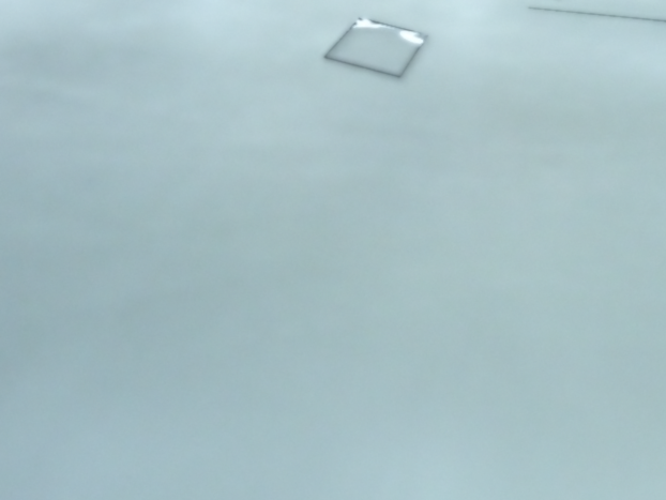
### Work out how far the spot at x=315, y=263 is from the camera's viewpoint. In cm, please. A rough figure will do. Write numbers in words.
Sixteen centimetres

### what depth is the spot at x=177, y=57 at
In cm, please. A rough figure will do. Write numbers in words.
Twenty-four centimetres

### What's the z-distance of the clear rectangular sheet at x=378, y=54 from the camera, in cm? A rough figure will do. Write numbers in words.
Twenty-three centimetres

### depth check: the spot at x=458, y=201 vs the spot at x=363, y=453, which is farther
The spot at x=458, y=201

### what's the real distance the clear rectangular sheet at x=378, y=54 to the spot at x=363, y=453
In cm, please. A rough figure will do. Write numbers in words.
Nineteen centimetres

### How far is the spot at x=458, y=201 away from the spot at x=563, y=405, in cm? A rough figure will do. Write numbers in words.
Eight centimetres

